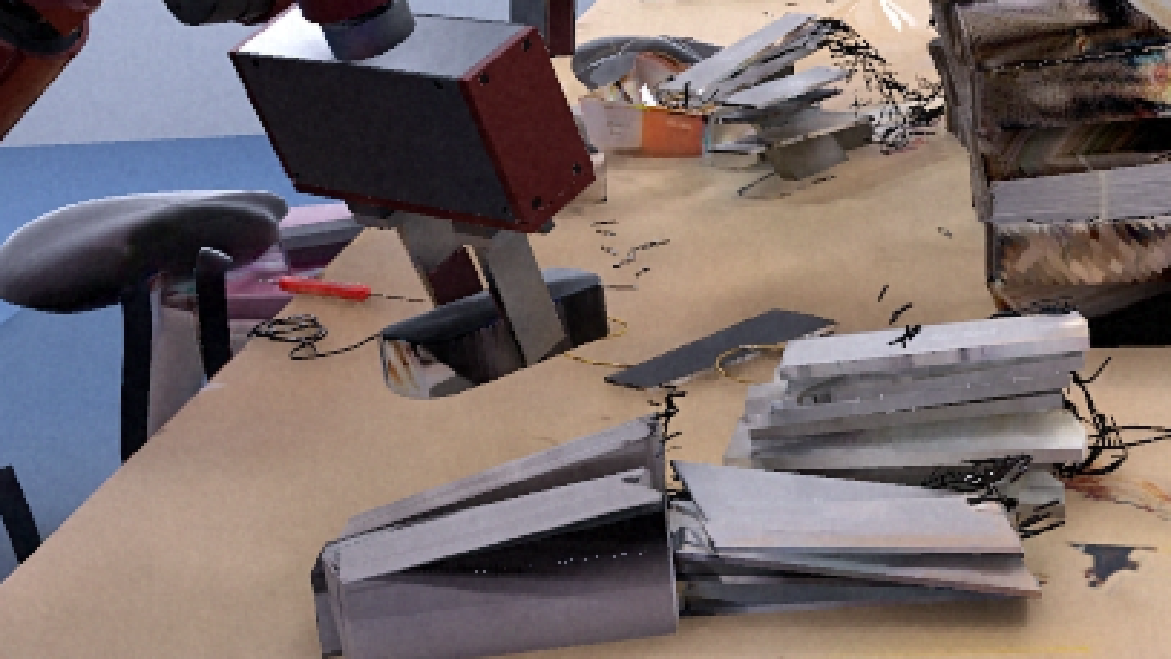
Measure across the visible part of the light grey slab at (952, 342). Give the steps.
Physical size ≈ 13.3 cm
Opposite edges: (780, 360), (1087, 329)
Apparent size = √((1087 - 780)² + (360 - 329)²) = 309 px
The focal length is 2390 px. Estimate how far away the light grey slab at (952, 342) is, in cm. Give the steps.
Distance = focal length × physical size / apparent size = 2390 × 13.3 / 309 = 102.9 cm
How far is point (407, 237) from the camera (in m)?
1.054
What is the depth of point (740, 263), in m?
1.399
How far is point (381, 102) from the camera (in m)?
0.980
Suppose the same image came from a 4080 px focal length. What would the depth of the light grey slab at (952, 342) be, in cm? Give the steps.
Distance = focal length × physical size / apparent size = 4080 × 13.3 / 309 = 175.6 cm
